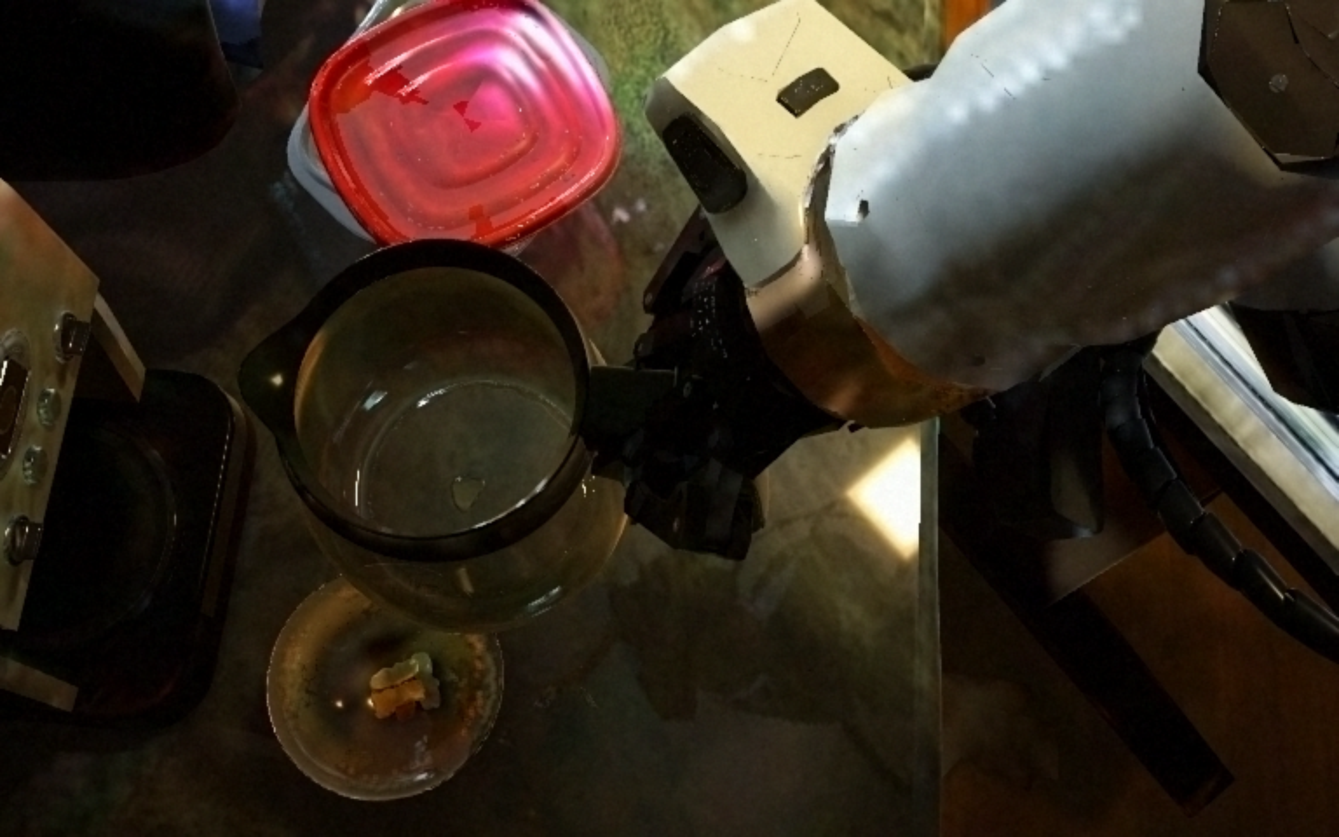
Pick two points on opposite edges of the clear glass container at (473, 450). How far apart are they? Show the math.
Physical span ≈ 17.4 cm
Endpoints: (292, 319), (611, 551)
Span in the image = √((611 − 292)² + (551 − 319)²) = 394 px
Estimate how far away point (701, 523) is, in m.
0.473
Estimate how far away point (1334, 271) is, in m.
0.358
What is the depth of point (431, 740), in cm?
74.8
